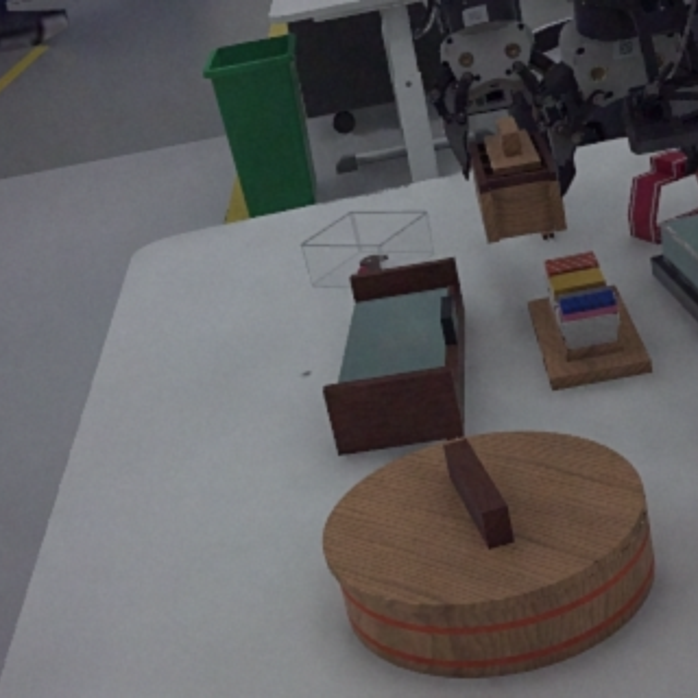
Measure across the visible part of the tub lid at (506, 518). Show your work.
Physical size ≈ 17.4 cm
Edge pixels: (323, 549), (645, 495)
Apparent size = sqrt((645 - 323)^2 + (549 - 495)^2) = 326 px
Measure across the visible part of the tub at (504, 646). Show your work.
Physical size ≈ 15.6 cm
Edge pixels: (364, 647), (654, 570)
Apparent size = sqrt((654 - 364)^2 + (647 - 570)^2) = 300 px
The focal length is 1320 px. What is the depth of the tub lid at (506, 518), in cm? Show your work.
Depth = focal length * physical size / apparent size = 1320 * 17.4 / 326 = 70.5 cm
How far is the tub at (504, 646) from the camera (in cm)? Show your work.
Depth = focal length * physical size / apparent size = 1320 * 15.6 / 300 = 68.6 cm
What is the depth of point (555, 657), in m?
0.656
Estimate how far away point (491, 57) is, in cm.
109.4
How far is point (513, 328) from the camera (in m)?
1.058
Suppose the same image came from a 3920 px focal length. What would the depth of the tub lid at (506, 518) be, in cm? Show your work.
Depth = focal length * physical size / apparent size = 3920 * 17.4 / 326 = 209.2 cm
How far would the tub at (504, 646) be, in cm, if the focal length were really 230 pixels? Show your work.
Depth = focal length * physical size / apparent size = 230 * 15.6 / 300 = 12.0 cm
